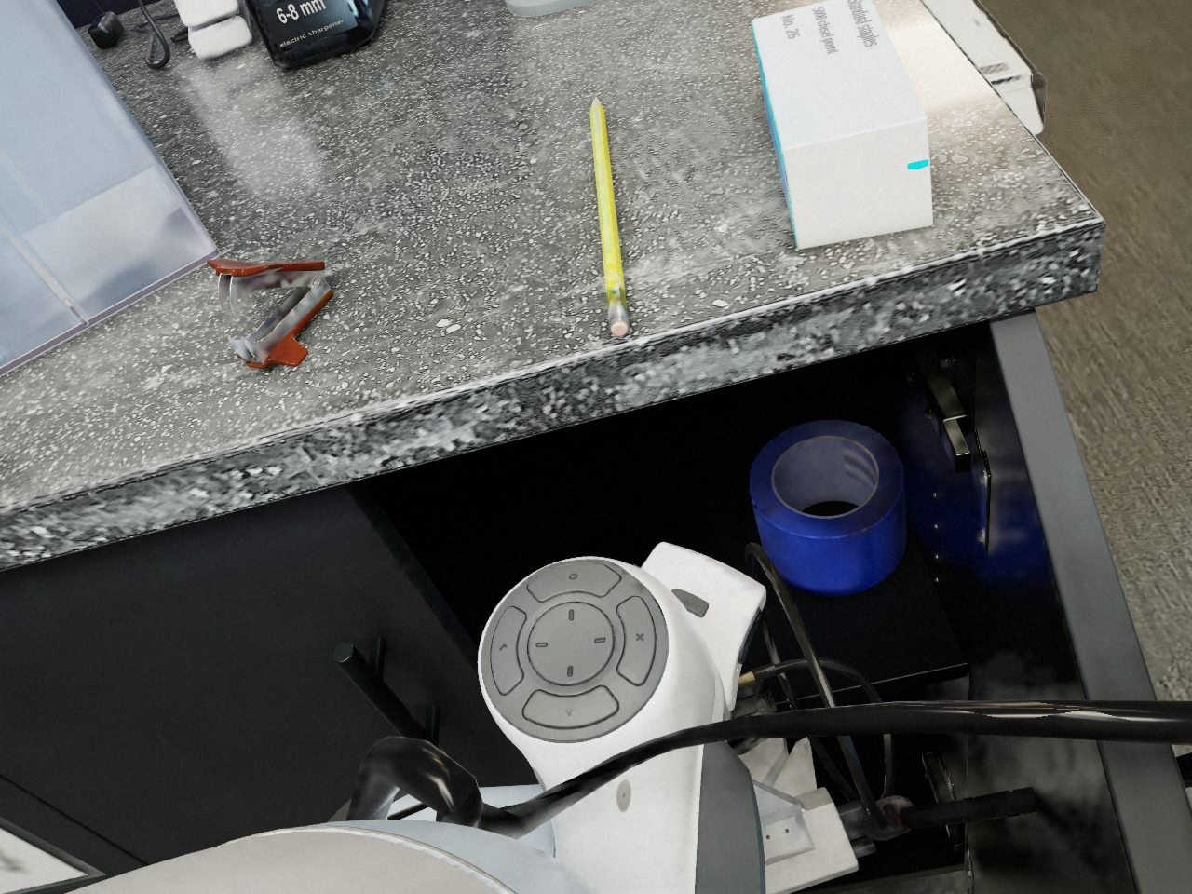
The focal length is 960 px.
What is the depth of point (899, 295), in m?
0.367
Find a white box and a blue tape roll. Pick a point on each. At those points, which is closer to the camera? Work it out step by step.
White box: at (846, 103), depth ~ 36.2 cm
Blue tape roll: at (879, 487), depth ~ 66.9 cm
Depths: 36.2 < 66.9
Closer: white box
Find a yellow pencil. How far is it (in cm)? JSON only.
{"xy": [596, 117], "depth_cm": 48.5}
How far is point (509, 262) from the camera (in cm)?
43.2
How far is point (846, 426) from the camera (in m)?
0.713
